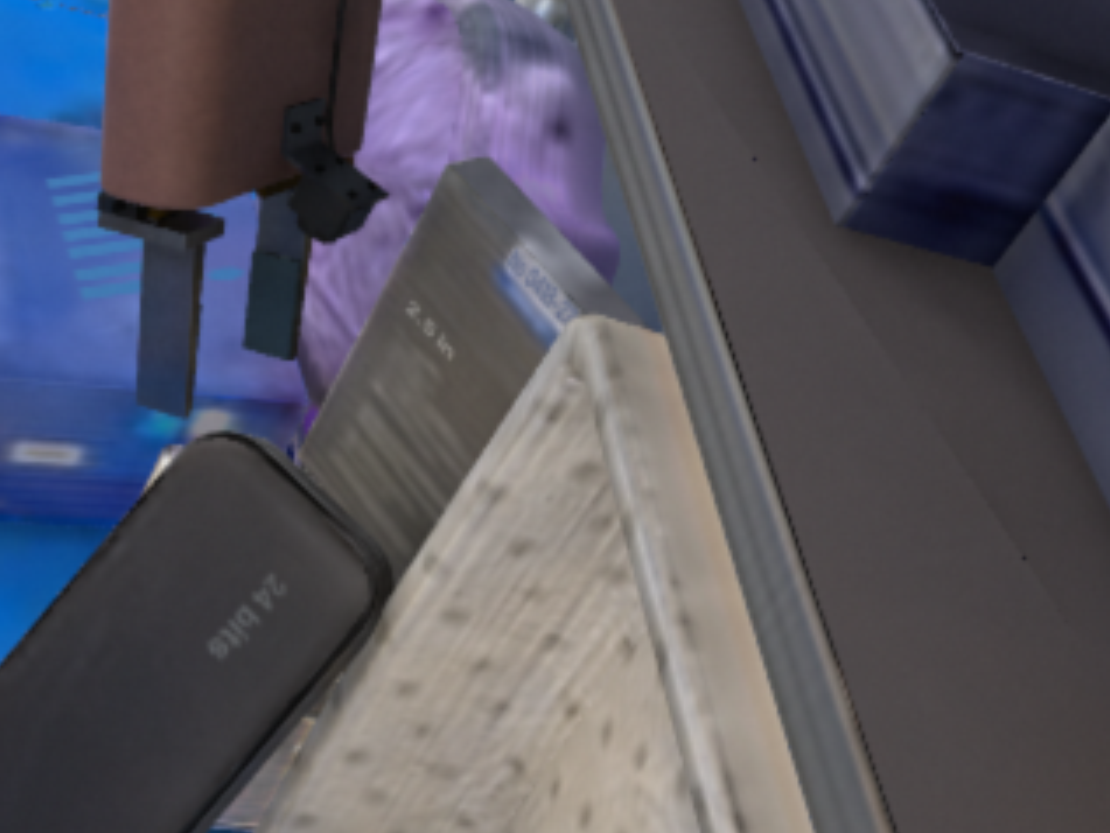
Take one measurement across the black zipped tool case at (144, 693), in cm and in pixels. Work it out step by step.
Actual size ≈ 10.8 cm
Edges: (45, 610), (248, 781)
Size in the image = √((248 − 45)² + (781 − 610)²) = 265 px
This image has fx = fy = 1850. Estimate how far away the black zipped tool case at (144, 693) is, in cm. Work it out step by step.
Depth = focal length × actual size / size in the image = 1850 × 10.8 / 265 = 75.4 cm
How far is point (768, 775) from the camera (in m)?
0.501
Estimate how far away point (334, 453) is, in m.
0.872
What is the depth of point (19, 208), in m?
0.932
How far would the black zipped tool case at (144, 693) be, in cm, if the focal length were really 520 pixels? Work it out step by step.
Depth = focal length × actual size / size in the image = 520 × 10.8 / 265 = 21.2 cm
